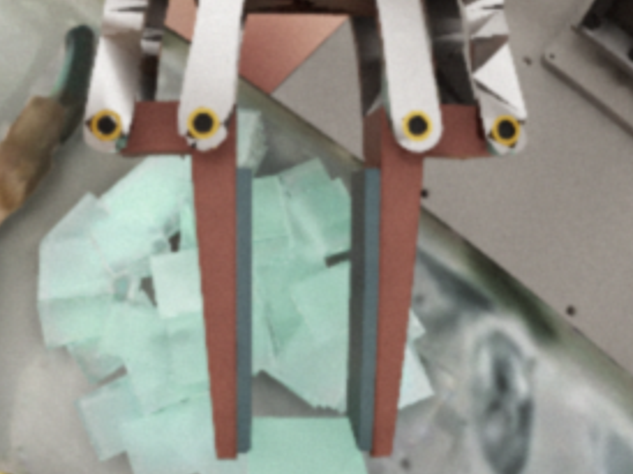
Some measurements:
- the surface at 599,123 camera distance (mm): 730
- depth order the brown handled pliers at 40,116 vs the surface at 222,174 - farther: brown handled pliers at 40,116
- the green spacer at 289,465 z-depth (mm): 134
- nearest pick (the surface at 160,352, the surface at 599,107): surface at 160,352
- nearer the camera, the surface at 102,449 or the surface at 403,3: surface at 403,3
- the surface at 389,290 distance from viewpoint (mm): 138
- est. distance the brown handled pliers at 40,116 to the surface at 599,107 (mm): 655
